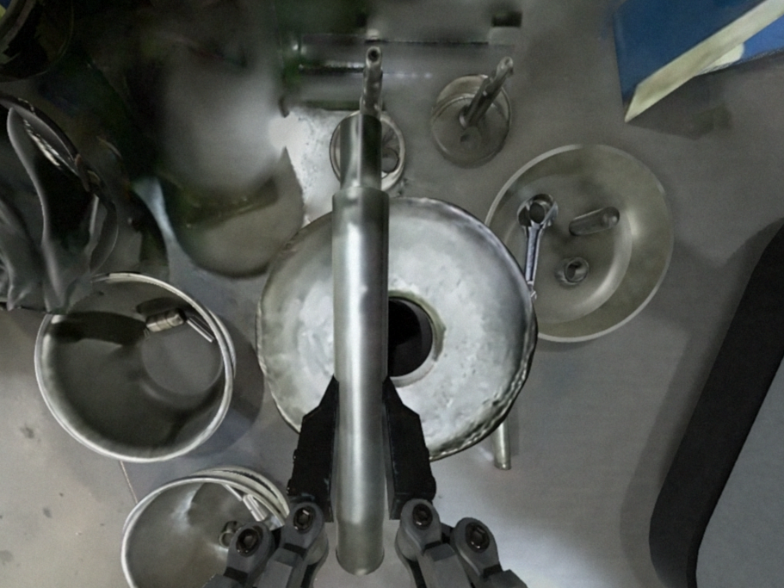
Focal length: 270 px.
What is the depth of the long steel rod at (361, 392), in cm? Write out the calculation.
Real size ~ 19.1 cm
Opposite edges: (361, 113), (361, 575)
Apparent size = 575 - 113 = 462 px
Distance from the camera = focal length * real size / apparent size = 270 * 19.1 / 462 = 11.2 cm
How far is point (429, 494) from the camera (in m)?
0.077
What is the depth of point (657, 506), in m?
0.338
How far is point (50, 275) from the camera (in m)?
0.289
